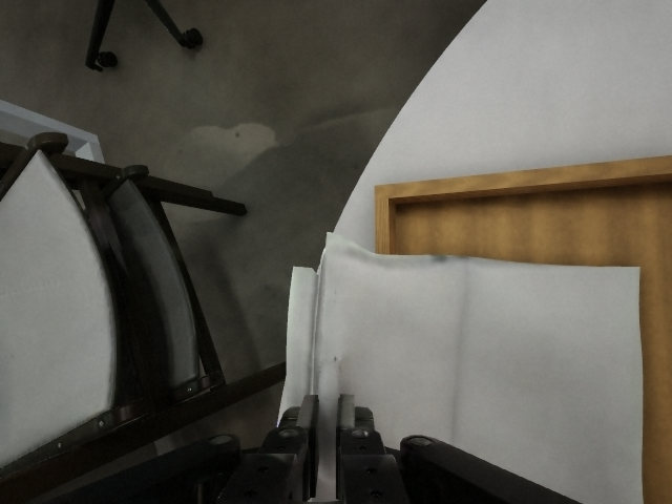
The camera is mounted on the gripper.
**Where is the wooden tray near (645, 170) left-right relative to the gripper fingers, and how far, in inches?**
Just about 5.5 inches to the right.

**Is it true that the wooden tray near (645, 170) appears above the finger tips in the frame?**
Yes.

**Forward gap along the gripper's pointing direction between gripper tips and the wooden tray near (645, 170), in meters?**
0.008 meters along the approach axis.

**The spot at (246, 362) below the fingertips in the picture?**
No.

